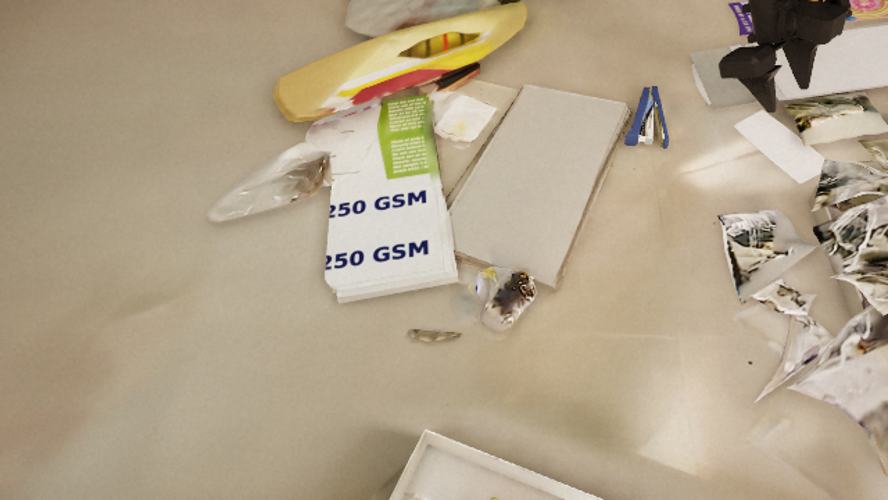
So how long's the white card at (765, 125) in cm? 13.4 cm
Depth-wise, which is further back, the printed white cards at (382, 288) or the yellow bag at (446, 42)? The yellow bag
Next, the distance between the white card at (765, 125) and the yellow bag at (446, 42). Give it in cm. 50.9 cm
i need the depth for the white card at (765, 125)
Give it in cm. 98.2 cm
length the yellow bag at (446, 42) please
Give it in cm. 44.1 cm
